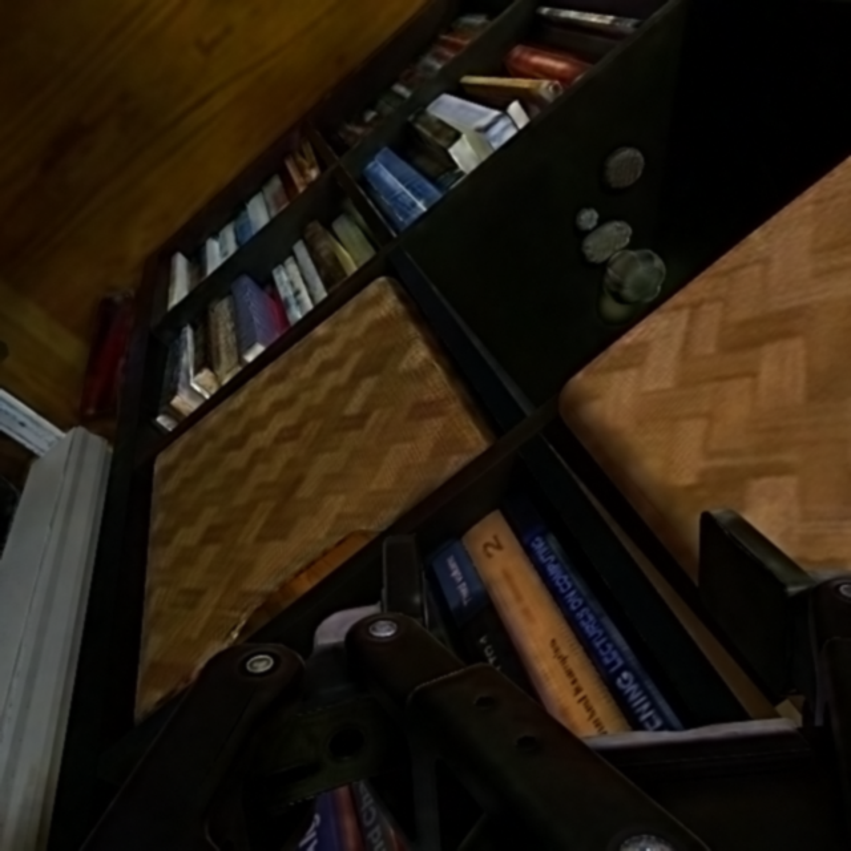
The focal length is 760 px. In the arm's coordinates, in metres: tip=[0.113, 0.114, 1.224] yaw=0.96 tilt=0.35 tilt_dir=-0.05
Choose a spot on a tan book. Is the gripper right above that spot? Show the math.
Tan book: pixel (517, 581)
Spot straight below the gripper: (245, 48)
Error right in the picture ≈ 0.054 m
Error up in the picture ≈ -0.168 m
Picture right, in the arm's axes = (cos(yaw), sin(yaw)) = (cos(0.96), sin(0.96)) = (0.574, 0.819)
Picture up, in the arm's axes = (-sin(yaw), cos(yaw)) = (-0.819, 0.574)
Move = error right × picture right + error up × picture up = 0.054 × (0.574, 0.819) + (-0.168) × (-0.819, 0.574) = (0.169, -0.052) m
Goal = tip + move = (0.113, 0.114) + (0.169, -0.052) = (0.282, 0.062) m
Distance to move = √(0.169² + (-0.052)²) = 0.177 m
Lined up (within 0.02 m)? 0.177 ≥ 0.02, so no
